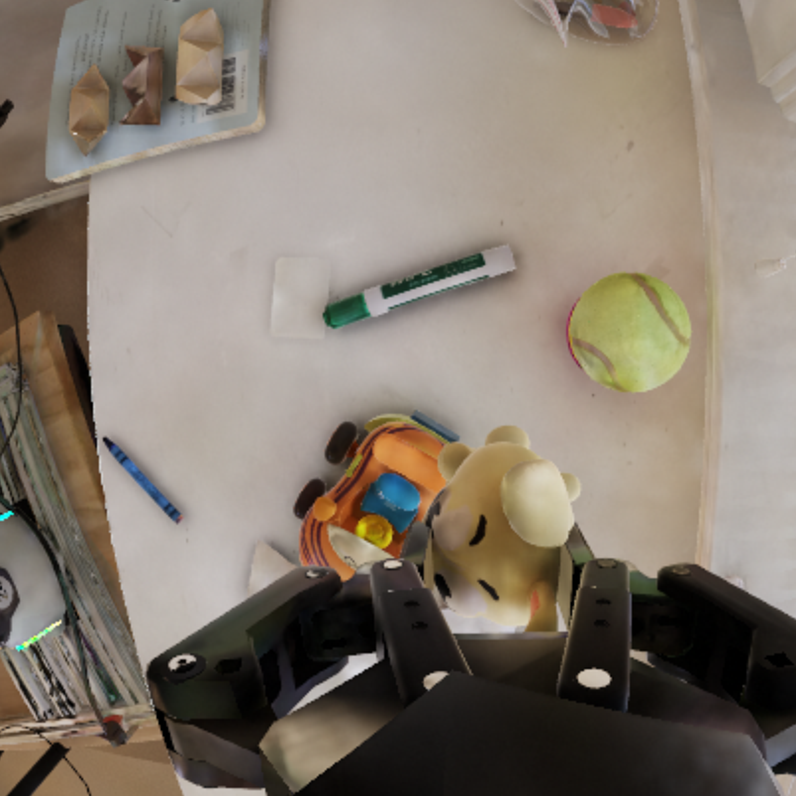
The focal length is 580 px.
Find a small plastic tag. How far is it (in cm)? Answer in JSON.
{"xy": [296, 321], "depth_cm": 34.8}
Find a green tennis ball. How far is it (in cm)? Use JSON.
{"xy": [650, 339], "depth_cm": 25.8}
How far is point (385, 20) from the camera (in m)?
0.307
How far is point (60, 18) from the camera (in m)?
0.528
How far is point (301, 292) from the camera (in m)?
0.344
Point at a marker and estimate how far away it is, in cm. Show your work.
Pixel: (480, 270)
Endpoints: (366, 304), (512, 255)
Span in the image = sqrt((512 - 366)**2 + (304 - 255)**2) = 154 px
Real span ~ 9.1 cm
Depth = focal length * real span / span in the image = 580 * 9.1 / 154 = 34.3 cm
